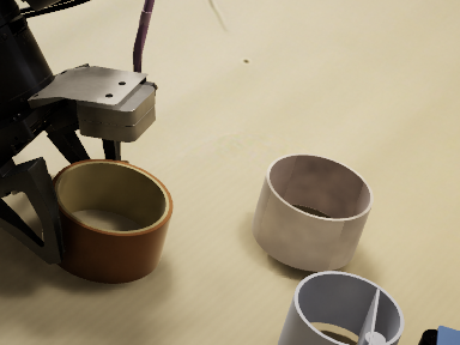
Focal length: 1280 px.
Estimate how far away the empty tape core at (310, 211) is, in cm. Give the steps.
True size: about 7.8 cm
Endpoints: (260, 195), (362, 229)
Size in the image = sqrt((362 - 260)^2 + (229 - 195)^2) = 108 px
Distance = focal length * true size / size in the image = 1280 * 7.8 / 108 = 92.4 cm
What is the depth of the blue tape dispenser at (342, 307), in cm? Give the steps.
True size: about 7.4 cm
Endpoints: (289, 307), (399, 307)
Size in the image = 399 - 289 = 110 px
Distance = focal length * true size / size in the image = 1280 * 7.4 / 110 = 86.1 cm
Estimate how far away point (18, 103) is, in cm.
85.0
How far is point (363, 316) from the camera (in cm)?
86.5
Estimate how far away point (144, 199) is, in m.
0.923
